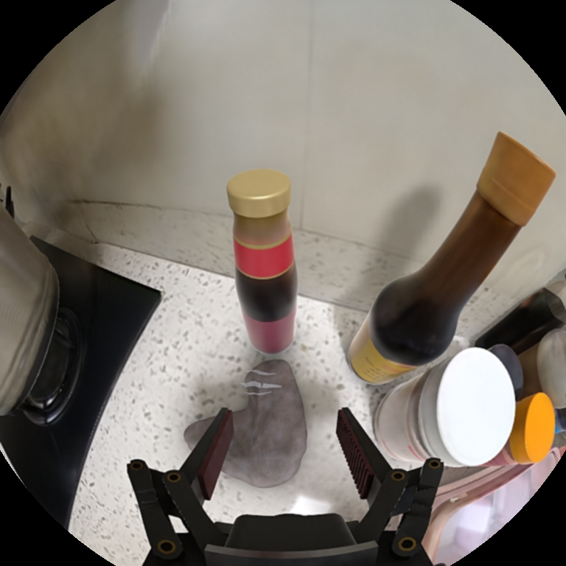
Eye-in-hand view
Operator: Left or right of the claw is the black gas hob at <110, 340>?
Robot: left
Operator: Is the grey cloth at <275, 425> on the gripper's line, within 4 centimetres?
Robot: Yes
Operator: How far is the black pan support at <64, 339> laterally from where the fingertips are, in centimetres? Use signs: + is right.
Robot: -29.8
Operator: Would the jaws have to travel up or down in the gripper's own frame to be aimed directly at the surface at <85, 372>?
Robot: down
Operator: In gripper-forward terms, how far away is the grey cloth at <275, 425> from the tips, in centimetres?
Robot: 3.1
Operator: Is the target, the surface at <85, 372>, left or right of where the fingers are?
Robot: left
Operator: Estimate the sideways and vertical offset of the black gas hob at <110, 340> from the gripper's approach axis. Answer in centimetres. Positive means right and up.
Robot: [-23.5, 2.6]
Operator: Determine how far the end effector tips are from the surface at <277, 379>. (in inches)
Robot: 2.6
